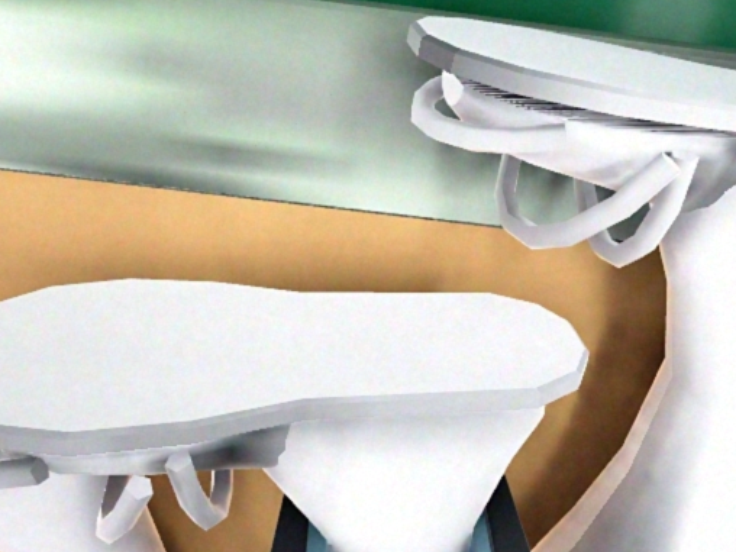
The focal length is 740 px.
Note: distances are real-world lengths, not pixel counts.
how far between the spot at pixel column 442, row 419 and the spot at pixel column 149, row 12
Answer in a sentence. I'd say 79 mm.
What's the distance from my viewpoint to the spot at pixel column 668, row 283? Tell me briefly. Depth: 126 mm.
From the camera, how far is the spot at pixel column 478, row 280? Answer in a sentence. I'd estimate 144 mm.
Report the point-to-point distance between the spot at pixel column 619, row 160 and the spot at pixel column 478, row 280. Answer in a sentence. That's roughly 53 mm.
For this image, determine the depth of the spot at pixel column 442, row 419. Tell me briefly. Maybe 102 mm.
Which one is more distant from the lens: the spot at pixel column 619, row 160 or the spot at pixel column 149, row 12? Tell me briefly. Farther: the spot at pixel column 149, row 12
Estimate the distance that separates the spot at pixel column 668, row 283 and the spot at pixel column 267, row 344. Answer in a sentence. That's roughly 69 mm.
